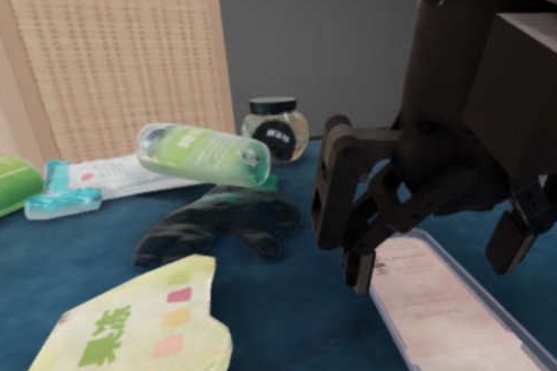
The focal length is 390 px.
The clear phone case package seen at 506,369 and the green bottle differ in depth, and the closer of them is the clear phone case package.
The physical length of the green bottle comes to roughly 13.9 centimetres.
The width of the green bottle is 5.6 centimetres.
The distance from the clear phone case package seen at 506,369 to the green bottle seen at 234,157 is 29.7 centimetres.
